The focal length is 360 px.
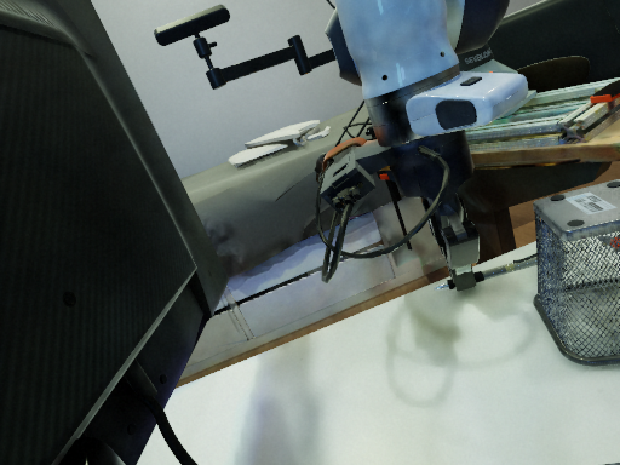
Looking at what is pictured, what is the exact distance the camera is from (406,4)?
276 mm

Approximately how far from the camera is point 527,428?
25.3cm

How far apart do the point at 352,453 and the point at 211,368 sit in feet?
5.51

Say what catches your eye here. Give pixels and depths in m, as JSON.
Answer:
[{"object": "tipped mesh bin", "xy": [562, 210], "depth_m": 0.280}]

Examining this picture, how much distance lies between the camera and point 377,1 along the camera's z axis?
279mm

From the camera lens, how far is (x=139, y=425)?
0.727ft

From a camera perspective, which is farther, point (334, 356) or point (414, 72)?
point (334, 356)

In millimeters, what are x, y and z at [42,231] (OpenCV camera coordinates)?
(-117, 0, 160)

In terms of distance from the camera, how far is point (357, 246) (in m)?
1.74

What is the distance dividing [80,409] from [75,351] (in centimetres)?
2.4

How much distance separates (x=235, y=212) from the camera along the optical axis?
159.7 cm

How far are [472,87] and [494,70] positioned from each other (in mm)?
535

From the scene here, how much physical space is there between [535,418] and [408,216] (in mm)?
1519

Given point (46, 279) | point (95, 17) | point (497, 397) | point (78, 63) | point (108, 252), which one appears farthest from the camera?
point (95, 17)

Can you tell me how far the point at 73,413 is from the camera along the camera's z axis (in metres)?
0.15

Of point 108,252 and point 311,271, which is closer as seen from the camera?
point 108,252

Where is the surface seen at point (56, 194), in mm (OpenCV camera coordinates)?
(-122, -18, 174)

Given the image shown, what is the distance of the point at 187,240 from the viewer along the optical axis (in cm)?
32.3
